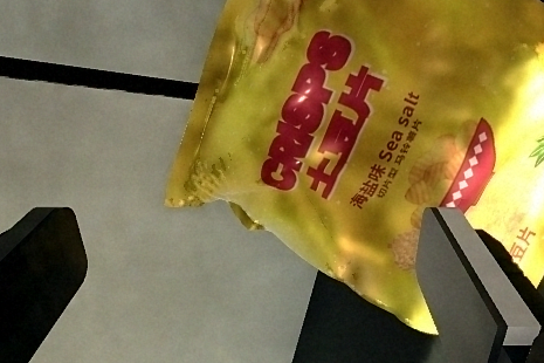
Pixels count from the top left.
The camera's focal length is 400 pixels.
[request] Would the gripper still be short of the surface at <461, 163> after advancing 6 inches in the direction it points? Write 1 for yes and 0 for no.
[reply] 0
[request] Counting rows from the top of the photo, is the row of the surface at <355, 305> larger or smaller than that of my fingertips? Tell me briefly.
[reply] The row number is larger for the surface at <355, 305>.
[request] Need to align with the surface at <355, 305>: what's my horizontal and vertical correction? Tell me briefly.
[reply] That's 2.5 inches right and 7.9 inches down.
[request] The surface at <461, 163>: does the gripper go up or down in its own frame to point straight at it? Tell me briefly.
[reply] Shift down.
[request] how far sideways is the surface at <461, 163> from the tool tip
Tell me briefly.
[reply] 3.3 inches right, roughly.
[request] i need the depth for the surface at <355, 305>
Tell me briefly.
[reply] Close to 13.5 inches.
